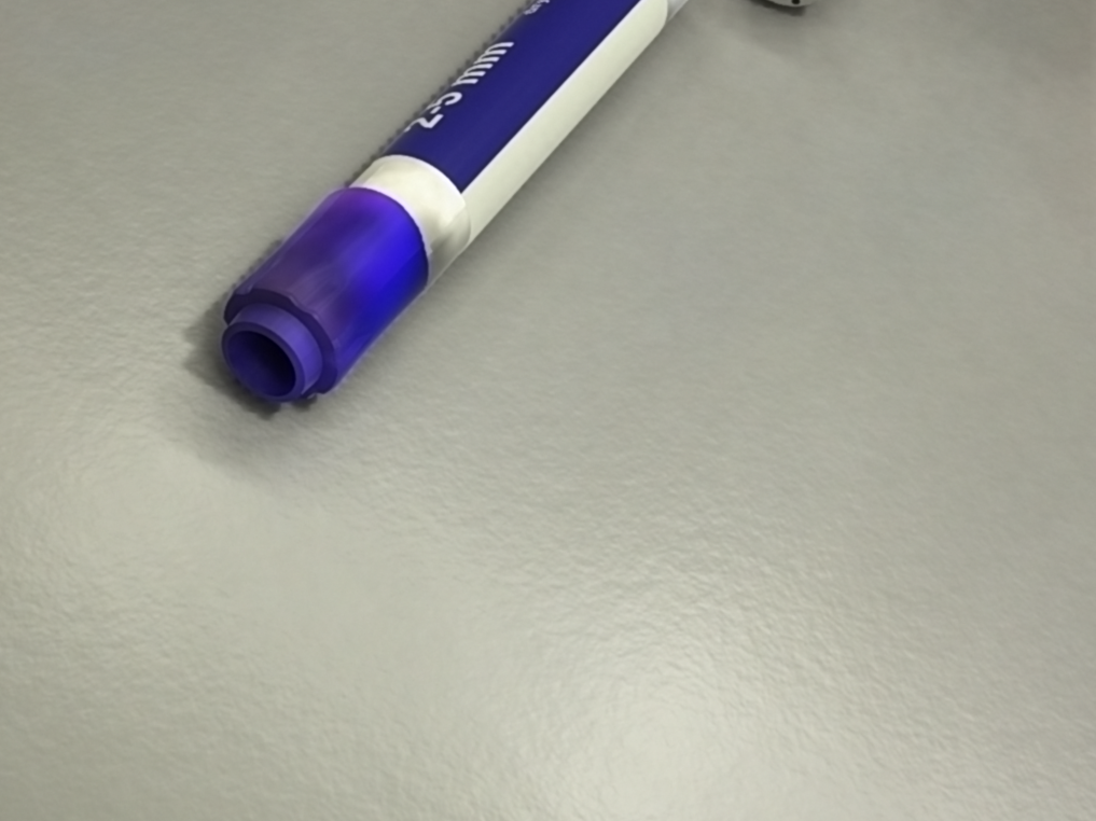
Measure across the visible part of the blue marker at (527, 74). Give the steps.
Actual span ≈ 1.8 cm
Edge pixels: (492, 42), (578, 121)
Span in pixels = √((578 − 492)² + (121 − 42)²) = 117 px
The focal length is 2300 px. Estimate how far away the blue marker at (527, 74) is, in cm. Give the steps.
Distance = focal length × actual span ÷ span in pixels = 2300 × 1.8 ÷ 117 = 35.4 cm
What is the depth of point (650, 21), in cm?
36.0
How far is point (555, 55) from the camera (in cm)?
34.2
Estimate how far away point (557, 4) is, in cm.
35.1
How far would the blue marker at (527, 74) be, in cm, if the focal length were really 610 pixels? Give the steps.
Distance = focal length × actual span ÷ span in pixels = 610 × 1.8 ÷ 117 = 9.4 cm
